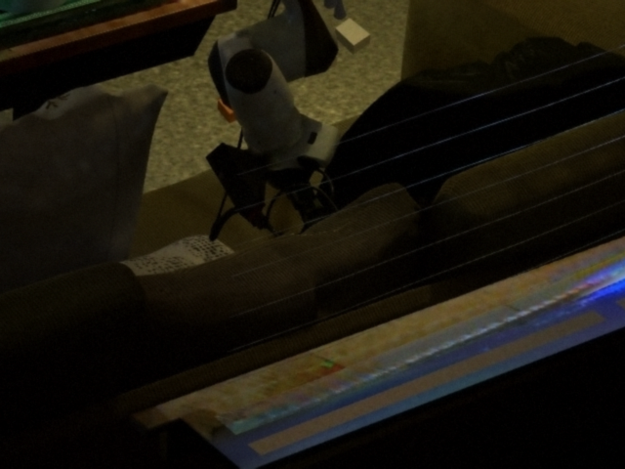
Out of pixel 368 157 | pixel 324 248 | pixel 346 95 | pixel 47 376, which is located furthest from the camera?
pixel 346 95

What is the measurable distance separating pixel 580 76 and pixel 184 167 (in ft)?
4.788

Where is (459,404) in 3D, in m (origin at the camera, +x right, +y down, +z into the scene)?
(0.176, 0.203, 3.641)

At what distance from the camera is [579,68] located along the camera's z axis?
14.640ft

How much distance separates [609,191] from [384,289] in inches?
13.93

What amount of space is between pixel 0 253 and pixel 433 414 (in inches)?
35.69

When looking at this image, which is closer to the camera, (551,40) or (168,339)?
(168,339)

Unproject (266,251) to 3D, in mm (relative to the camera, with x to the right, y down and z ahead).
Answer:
(-62, 23, 4069)

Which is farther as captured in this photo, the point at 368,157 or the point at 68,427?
the point at 368,157

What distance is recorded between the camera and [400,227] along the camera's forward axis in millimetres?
4131

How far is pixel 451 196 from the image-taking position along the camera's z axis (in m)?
4.111

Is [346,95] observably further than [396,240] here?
Yes

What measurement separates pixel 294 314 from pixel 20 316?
428 millimetres

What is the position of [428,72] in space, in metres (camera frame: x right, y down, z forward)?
(0.166, -0.232, 4.364)

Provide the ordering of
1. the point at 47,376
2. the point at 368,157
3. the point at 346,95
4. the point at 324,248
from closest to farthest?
the point at 47,376, the point at 324,248, the point at 368,157, the point at 346,95

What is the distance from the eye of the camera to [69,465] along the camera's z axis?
381.3cm

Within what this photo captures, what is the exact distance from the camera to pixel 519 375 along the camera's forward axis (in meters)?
3.700

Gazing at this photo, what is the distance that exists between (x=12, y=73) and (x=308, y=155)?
59.0 cm

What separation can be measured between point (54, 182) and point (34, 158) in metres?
0.050

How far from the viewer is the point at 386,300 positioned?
408.0cm

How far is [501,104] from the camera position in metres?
4.385

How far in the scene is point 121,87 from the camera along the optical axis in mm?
6022

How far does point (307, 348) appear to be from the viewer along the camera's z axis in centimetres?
399.8
